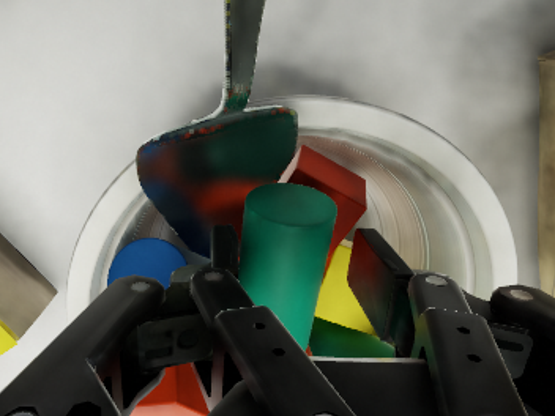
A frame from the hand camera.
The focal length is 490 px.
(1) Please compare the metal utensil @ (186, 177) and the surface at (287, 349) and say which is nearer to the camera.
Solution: the surface at (287, 349)
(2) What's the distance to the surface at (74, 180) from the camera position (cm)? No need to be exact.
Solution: 20 centimeters
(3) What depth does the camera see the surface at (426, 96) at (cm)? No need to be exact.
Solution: 22 centimeters
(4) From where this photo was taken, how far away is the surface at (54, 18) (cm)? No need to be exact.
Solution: 18 centimeters
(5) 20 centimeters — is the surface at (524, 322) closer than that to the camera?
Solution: yep
